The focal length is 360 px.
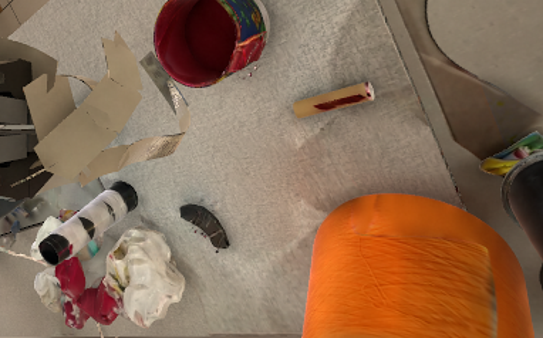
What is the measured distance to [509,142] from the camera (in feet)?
1.167

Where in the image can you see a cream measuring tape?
(49, 104)

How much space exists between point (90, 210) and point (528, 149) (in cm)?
44.9

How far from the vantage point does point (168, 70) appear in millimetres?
296

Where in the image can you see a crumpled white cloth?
[140, 263]

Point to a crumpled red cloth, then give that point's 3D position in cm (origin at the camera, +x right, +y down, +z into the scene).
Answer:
(78, 311), at (-28.1, 19.8, 49.7)

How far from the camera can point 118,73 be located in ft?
0.419

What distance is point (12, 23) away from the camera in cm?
133.5

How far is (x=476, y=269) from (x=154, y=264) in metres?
0.354

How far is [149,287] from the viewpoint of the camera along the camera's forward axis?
46.1 cm

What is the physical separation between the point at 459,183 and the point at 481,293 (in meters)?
0.130

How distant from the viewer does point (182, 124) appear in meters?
0.216

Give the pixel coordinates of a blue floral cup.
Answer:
(205, 44)

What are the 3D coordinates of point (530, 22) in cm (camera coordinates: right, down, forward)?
(19.2, -11.9, 31.0)

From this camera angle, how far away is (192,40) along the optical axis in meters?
0.330

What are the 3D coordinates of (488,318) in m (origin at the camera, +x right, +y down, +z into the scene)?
(0.123, 0.086, 0.266)

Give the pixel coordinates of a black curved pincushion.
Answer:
[215,235]

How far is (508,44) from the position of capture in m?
0.321
